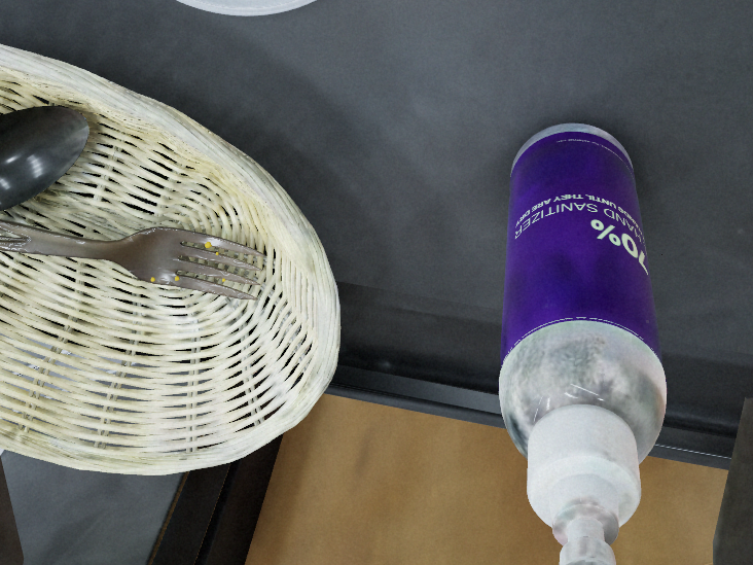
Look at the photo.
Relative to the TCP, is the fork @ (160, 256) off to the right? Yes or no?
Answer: No.
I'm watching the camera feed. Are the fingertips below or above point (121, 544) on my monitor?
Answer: The fingertips appear above point (121, 544) in the photo.
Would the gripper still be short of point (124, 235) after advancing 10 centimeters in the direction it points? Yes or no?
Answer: Yes.
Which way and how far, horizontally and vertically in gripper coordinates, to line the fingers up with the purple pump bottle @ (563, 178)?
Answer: Go 6.4 centimeters right and 12.2 centimeters down.
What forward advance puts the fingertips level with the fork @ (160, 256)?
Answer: Something like 30.0 centimeters.
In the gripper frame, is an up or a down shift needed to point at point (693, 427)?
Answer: Go down.
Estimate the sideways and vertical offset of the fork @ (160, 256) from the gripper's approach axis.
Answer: You'd move 8.3 centimeters left and 18.5 centimeters down.
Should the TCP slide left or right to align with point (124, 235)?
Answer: Pretty sure it's left.
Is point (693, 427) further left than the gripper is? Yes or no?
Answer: No.
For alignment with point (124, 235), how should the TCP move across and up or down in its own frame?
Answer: It's 10.0 centimeters left and 18.3 centimeters down.
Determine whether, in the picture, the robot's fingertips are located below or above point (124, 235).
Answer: The robot's fingertips appear below point (124, 235) in the picture.
